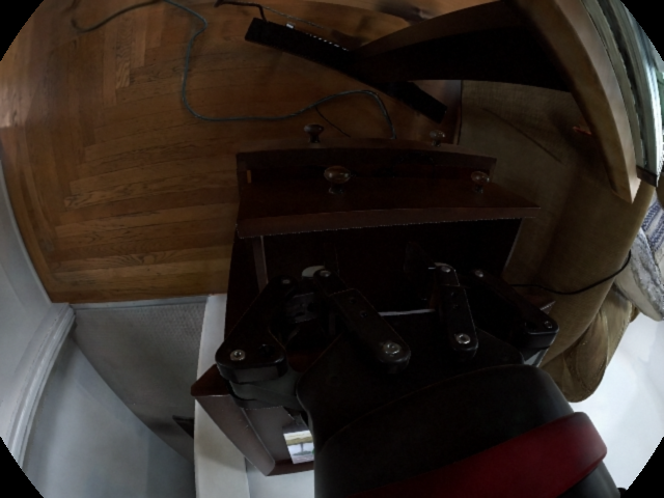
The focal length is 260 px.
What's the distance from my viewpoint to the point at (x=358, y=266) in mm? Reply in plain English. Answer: The range from the camera to the point at (x=358, y=266) is 359 mm.
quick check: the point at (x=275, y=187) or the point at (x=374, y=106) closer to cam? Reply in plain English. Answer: Of the point at (x=275, y=187) and the point at (x=374, y=106), the camera is closer to the point at (x=275, y=187).
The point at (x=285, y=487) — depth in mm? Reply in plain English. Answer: From the viewpoint of this photo, the point at (x=285, y=487) is 413 mm away.
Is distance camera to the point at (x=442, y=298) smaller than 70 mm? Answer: No
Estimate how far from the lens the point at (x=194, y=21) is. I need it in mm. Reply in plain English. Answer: The photo places the point at (x=194, y=21) at a depth of 467 mm.
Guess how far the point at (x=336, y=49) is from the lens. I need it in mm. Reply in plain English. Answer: The point at (x=336, y=49) lies at roughly 532 mm from the camera.
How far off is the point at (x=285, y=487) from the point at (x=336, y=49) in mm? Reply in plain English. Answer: The actual distance between the point at (x=336, y=49) and the point at (x=285, y=487) is close to 1056 mm.
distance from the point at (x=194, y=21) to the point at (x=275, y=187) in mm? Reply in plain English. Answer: Going straight from the point at (x=194, y=21) to the point at (x=275, y=187) covers 698 mm.
